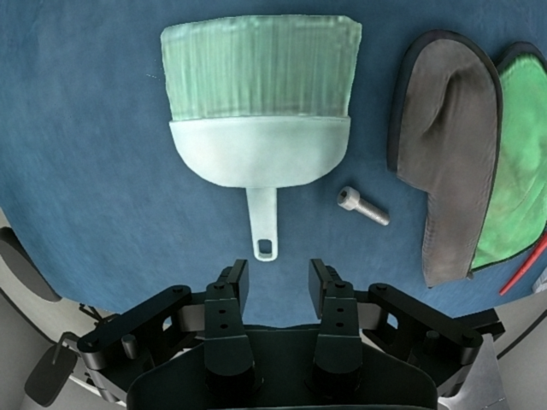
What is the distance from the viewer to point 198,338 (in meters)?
0.351

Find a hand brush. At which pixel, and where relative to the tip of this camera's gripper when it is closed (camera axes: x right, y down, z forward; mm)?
(242, 118), offset (-23, -97, 0)

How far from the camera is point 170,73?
13.3 centimetres

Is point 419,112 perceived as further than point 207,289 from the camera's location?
Yes

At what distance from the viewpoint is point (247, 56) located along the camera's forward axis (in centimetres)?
12.7

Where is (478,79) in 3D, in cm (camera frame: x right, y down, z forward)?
(13.2, -8.1, 10.9)

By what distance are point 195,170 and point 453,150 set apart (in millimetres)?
180

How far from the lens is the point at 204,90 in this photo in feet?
0.457

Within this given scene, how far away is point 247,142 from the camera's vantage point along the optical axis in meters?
0.157

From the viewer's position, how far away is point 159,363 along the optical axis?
7.8 centimetres

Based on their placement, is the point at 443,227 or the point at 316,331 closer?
the point at 316,331

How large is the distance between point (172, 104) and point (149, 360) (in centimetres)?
14.4

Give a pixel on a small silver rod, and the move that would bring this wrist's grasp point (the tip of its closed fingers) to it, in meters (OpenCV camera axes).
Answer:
(352, 200), offset (0.053, -0.047, 0.025)

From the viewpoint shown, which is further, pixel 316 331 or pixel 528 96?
pixel 528 96

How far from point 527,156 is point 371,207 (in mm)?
159

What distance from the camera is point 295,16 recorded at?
11.4 cm

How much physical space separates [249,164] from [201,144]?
35mm

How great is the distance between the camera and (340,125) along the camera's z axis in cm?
14.6

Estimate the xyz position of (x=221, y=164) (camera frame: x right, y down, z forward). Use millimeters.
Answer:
(-35, -28, 167)
